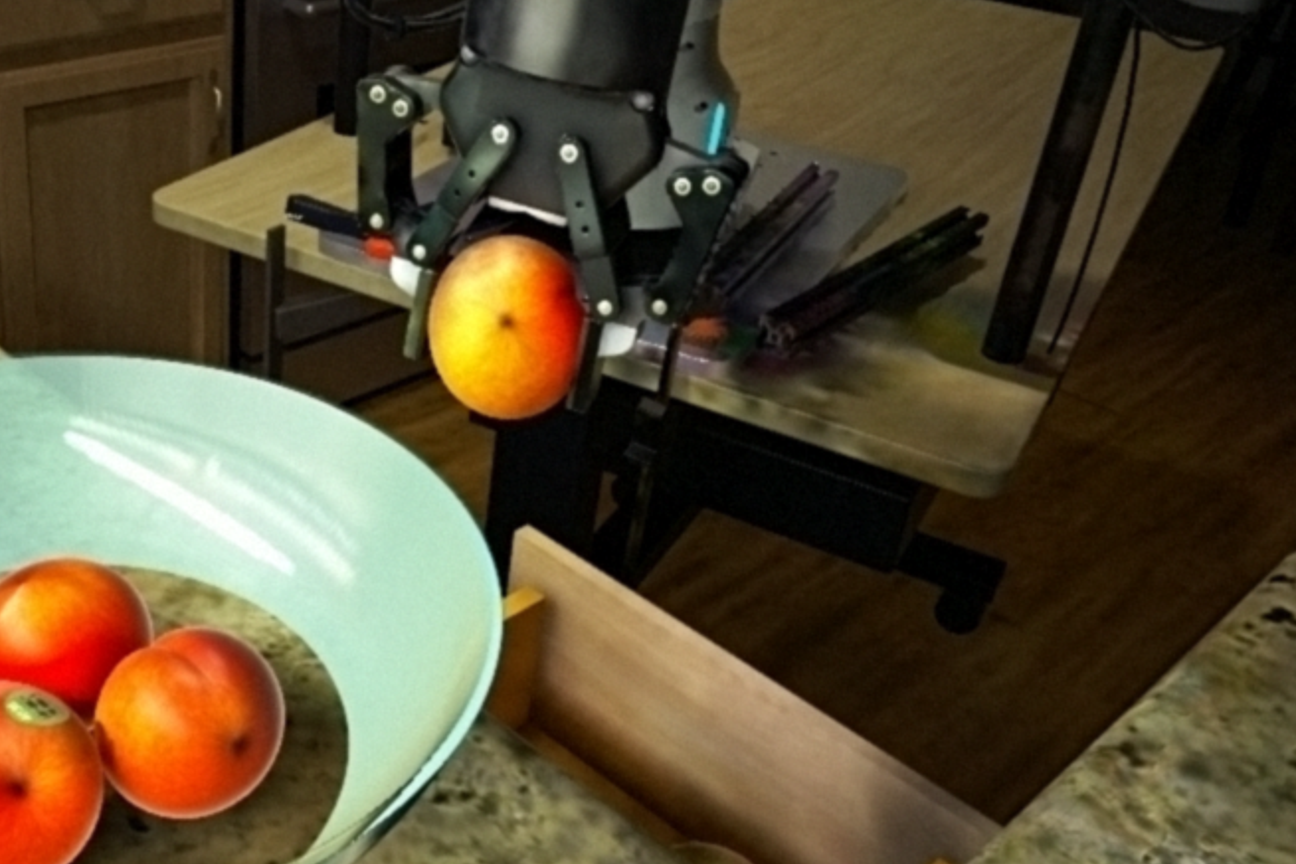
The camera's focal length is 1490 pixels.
- gripper opening for the orange fruit at (495, 307): 6 centimeters
- depth to the orange fruit at (495, 307): 53 centimeters
